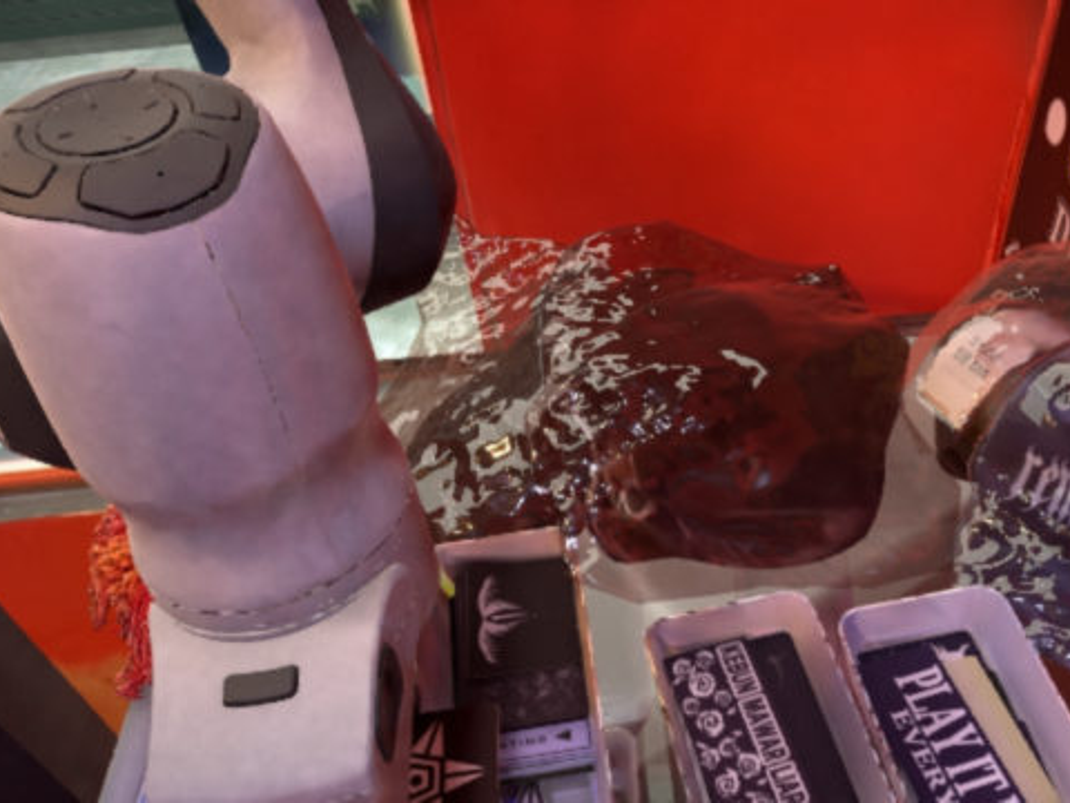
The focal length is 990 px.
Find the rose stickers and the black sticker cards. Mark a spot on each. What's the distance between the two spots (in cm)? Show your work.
Rose stickers: at (756, 734), depth ≈ 47.3 cm
Black sticker cards: at (527, 705), depth ≈ 48.7 cm
Difference in the image plane ≈ 11.1 cm
Depth difference = 48.7 - 47.3 = 1.4 cm
Distance = √(difference in the image plane² + depth difference²) = √(11.1² + 1.4²) = 11.2 cm
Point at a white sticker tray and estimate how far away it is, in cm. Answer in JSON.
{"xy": [952, 607], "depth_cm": 50.0}
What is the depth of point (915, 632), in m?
0.505
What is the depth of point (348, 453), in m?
0.279
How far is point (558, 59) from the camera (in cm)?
82.6
